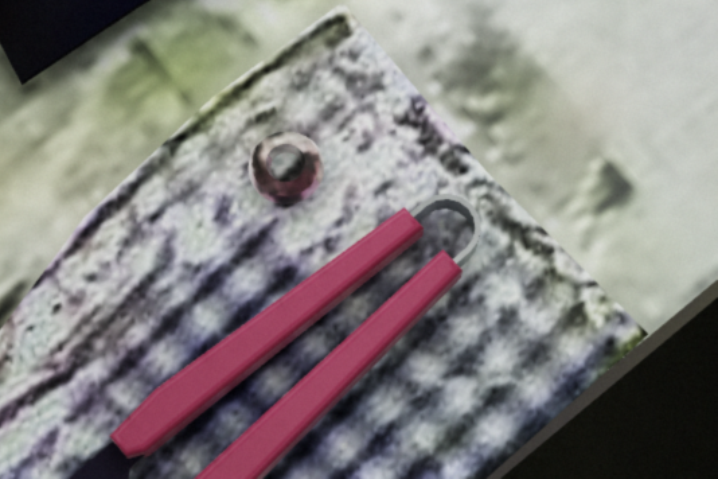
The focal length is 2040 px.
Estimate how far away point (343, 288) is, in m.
0.349
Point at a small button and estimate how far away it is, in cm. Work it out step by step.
Pixel: (274, 156)
Opposite edges: (249, 168), (324, 168)
Size in pixels = 324 − 249 = 75 px
Real size ≈ 1.3 cm
Distance = focal length × real size ÷ size in pixels = 2040 × 1.3 ÷ 75 = 35.4 cm
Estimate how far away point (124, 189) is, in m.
0.365
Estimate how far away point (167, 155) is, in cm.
36.7
